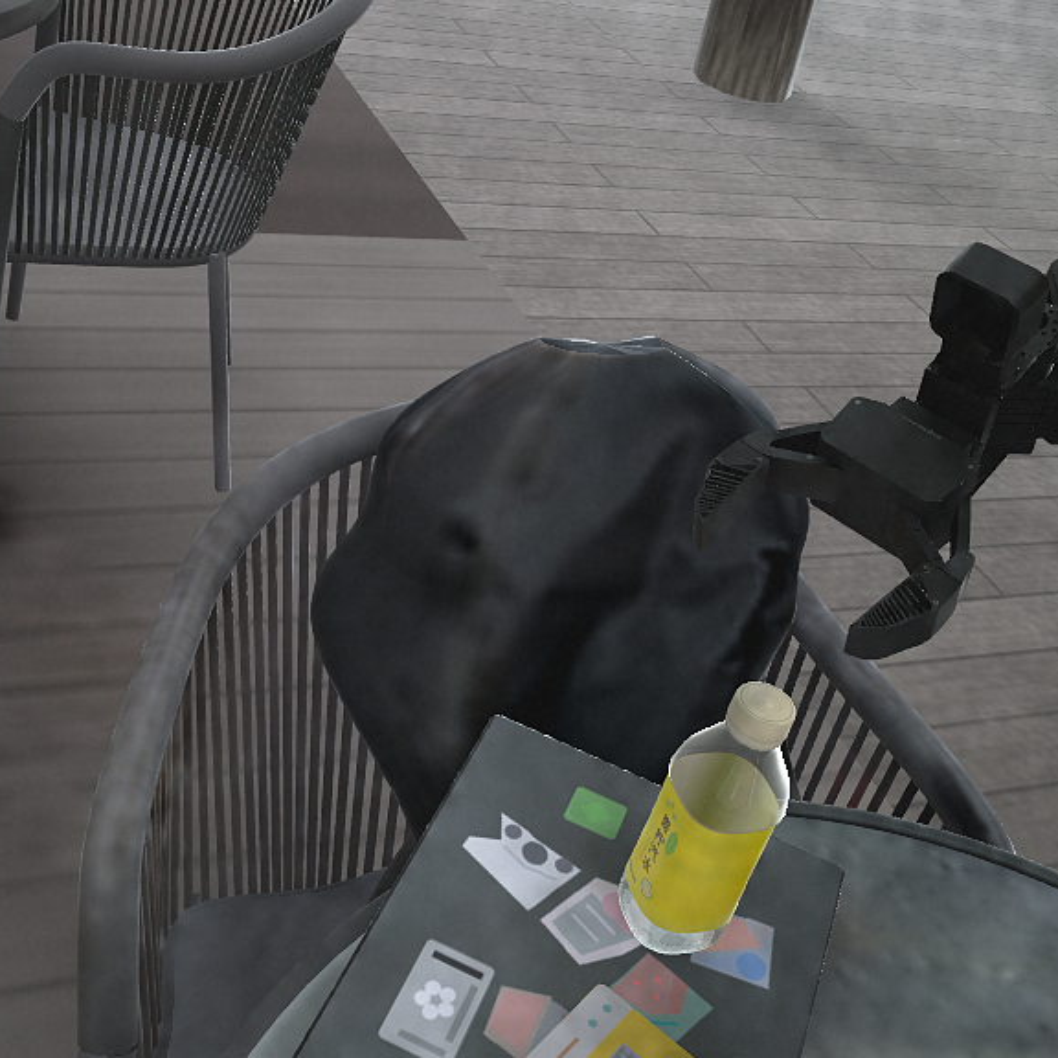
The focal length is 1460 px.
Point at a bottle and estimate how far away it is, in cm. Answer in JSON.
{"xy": [691, 902], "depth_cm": 76.0}
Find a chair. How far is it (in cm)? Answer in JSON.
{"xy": [182, 974], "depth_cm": 112.3}
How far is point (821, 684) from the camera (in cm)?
227.1
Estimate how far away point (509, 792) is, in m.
0.868
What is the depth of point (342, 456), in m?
1.125
